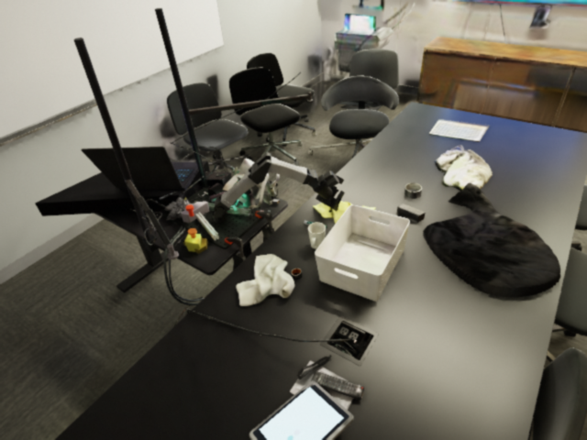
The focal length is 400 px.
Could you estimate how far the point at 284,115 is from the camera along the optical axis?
3740 mm

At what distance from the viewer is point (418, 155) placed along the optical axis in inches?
98.35

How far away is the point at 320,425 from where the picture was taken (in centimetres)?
118.8

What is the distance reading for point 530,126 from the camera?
2694 millimetres

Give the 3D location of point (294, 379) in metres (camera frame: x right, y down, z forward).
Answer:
(0.005, 0.549, 1.383)

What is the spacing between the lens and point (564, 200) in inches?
80.99

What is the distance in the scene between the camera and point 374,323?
5.060 ft

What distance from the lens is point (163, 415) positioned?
131.2 cm

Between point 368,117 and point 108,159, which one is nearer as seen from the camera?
point 108,159

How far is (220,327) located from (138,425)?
0.426m

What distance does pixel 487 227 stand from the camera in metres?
1.866

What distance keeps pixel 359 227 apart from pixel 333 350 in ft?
2.156

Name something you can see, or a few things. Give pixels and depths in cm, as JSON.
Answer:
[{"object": "cream cloth", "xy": [462, 172], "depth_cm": 222.7}, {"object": "remote control", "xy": [351, 389], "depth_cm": 131.9}, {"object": "black cloth", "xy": [515, 258], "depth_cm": 169.3}, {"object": "white box", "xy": [339, 257], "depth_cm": 183.1}]

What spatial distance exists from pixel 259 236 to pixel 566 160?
6.782 feet

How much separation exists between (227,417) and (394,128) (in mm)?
2176

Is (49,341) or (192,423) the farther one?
(49,341)

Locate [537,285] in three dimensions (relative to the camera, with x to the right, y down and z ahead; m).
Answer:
(0.958, 0.258, 1.579)

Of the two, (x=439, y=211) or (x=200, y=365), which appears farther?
(x=439, y=211)
